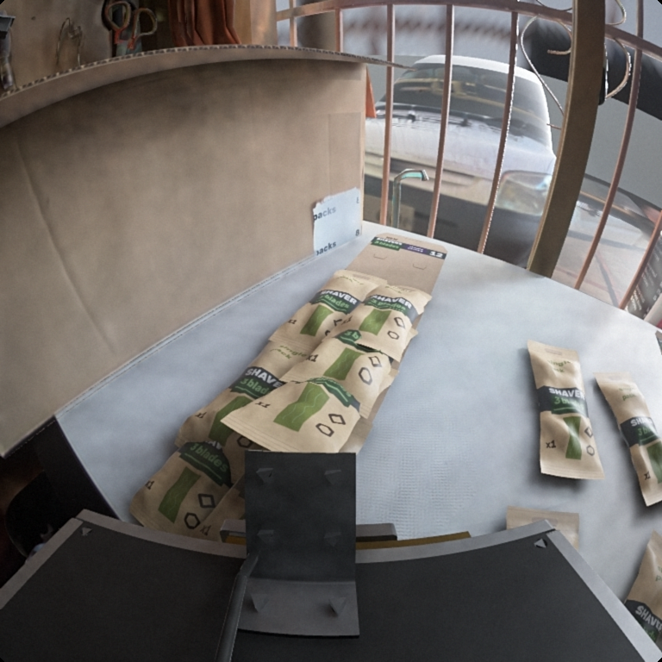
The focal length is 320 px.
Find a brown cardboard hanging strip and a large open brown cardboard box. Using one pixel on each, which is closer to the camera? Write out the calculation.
Brown cardboard hanging strip: pixel (385, 260), depth ≈ 42.1 cm
Large open brown cardboard box: pixel (110, 230), depth ≈ 21.0 cm
Depths: 21.0 < 42.1
Answer: large open brown cardboard box
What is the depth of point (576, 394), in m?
0.224
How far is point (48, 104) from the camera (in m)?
0.119
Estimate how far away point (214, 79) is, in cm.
20.4
